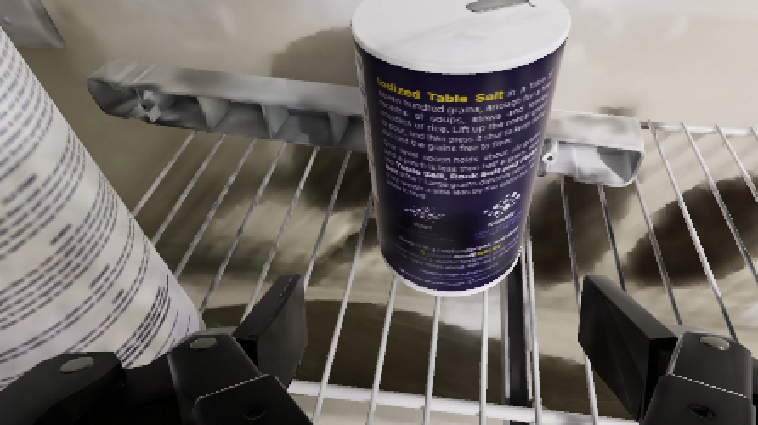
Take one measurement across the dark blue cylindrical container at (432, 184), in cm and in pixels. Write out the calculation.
Actual size ≈ 7.9 cm
Edges: (362, 112), (542, 152)
Size in the image = √((542 − 362)² + (152 − 112)²) = 184 px
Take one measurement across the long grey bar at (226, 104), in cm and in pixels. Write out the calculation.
Actual size ≈ 4.6 cm
Edges: (223, 133), (231, 73)
Size in the image = √((231 − 223)² + (133 − 73)²) = 61 px
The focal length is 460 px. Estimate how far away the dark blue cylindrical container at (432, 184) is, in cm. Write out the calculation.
Depth = focal length × actual size / size in the image = 460 × 7.9 / 184 = 19.8 cm
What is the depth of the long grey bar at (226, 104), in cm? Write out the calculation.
Depth = focal length × actual size / size in the image = 460 × 4.6 / 61 = 34.7 cm
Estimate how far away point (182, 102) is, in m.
0.380
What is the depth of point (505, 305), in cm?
25.6
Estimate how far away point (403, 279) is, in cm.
25.1
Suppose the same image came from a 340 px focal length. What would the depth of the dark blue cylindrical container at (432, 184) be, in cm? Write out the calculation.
Depth = focal length × actual size / size in the image = 340 × 7.9 / 184 = 14.6 cm
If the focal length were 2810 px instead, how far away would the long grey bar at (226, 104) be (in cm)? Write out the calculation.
Depth = focal length × actual size / size in the image = 2810 × 4.6 / 61 = 211.9 cm
